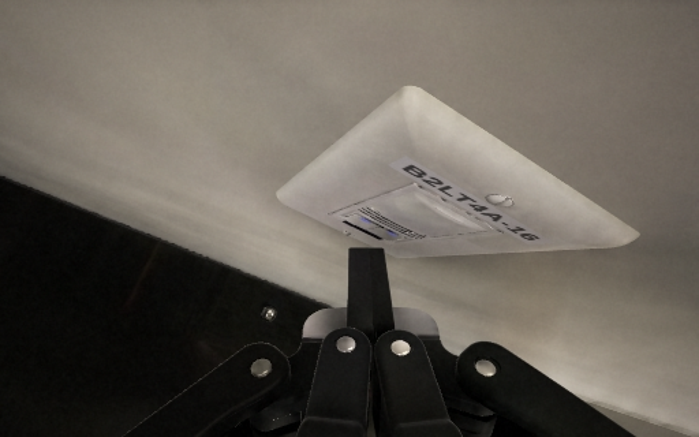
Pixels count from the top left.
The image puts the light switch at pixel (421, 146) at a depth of 8.5cm.
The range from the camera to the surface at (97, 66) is 12.0cm.
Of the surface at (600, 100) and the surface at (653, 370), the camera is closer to the surface at (600, 100).
